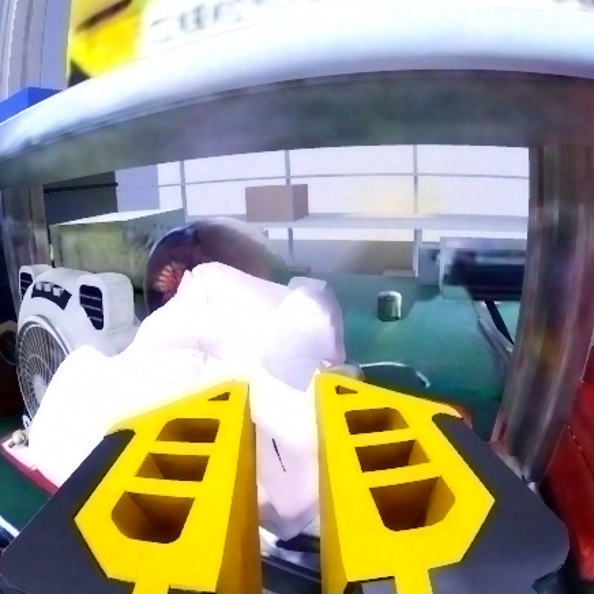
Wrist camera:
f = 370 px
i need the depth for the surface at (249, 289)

Approximately 12.7 cm.

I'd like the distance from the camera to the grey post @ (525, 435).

The camera is 30.3 cm from the grey post @ (525, 435).

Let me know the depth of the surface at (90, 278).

The depth is 28.7 cm.

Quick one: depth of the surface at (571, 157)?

Around 22.1 cm.

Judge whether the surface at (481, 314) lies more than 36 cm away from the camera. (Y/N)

Y.

